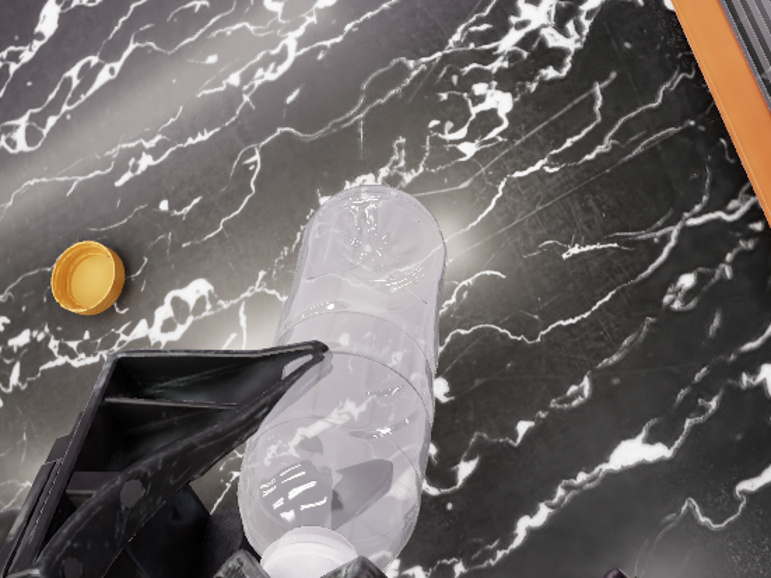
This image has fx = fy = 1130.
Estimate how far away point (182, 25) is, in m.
0.679
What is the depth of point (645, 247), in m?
0.553
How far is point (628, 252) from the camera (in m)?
0.555
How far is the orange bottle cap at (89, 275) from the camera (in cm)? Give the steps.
Actual size ~ 4.0 cm
Edges: (71, 311), (104, 246)
Size in the image = sqrt((104 - 71)**2 + (311 - 246)**2) = 73 px
Distance = focal length * actual size / size in the image = 1130 * 4.0 / 73 = 61.9 cm
